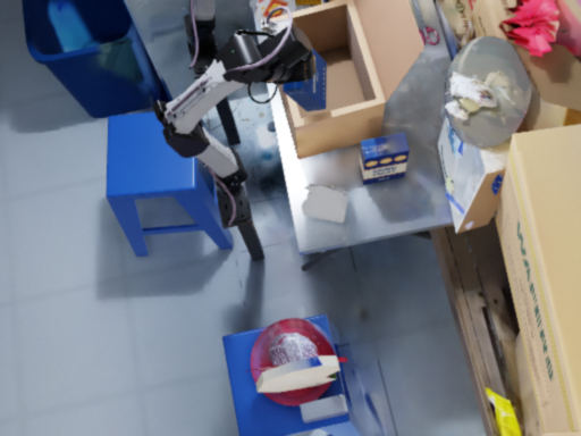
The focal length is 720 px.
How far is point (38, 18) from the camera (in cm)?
244.7
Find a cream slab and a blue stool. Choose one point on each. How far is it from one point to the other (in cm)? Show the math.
Cream slab: pixel (286, 375), depth ≈ 162.5 cm
Blue stool: pixel (141, 151), depth ≈ 216.0 cm
Difference in the image plane ≈ 70.3 cm
Depth difference = 216.0 - 162.5 = 53.5 cm
Total distance = √(difference in the image plane² + depth difference²) = √(70.3² + 53.5²) = 88.3 cm
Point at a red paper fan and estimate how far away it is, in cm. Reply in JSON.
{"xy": [535, 43], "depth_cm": 155.3}
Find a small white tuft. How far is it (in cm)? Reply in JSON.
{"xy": [453, 109], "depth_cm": 152.2}
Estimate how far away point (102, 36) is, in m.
2.859
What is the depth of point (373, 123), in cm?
184.2
